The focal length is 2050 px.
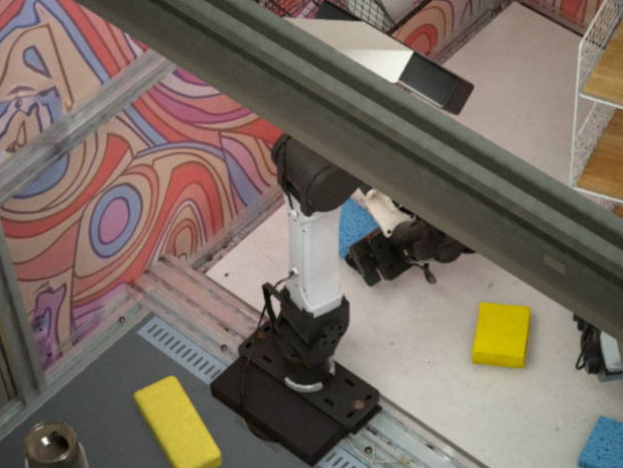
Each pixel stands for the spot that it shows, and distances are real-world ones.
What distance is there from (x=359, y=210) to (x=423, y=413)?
0.352 metres

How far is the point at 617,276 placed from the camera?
61.04 inches

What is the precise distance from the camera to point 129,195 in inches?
107.59

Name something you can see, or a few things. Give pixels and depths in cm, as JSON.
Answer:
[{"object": "yellow cleaning sponge", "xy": [499, 333], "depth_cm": 270.3}, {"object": "white wire shelf", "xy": [608, 149], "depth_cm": 261.0}]

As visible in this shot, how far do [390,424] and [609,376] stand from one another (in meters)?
0.327

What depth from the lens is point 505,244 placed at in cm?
162.2

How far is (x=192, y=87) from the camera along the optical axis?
272.4 cm

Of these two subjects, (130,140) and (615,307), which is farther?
(130,140)

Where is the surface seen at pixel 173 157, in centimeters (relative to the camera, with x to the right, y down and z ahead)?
(-18.6, -10.3, 277.3)

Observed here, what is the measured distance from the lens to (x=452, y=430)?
2.644 m

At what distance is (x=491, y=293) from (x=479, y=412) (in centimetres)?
19.9

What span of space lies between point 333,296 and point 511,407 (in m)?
0.294

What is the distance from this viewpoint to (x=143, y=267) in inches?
112.11

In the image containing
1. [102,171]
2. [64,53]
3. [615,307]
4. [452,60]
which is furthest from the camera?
[452,60]

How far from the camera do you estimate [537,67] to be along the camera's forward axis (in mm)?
3059

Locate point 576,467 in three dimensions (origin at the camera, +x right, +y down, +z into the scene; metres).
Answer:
(0.335, 0.296, 2.593)

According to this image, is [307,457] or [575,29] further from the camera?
[575,29]

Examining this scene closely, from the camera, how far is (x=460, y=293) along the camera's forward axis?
2.790m
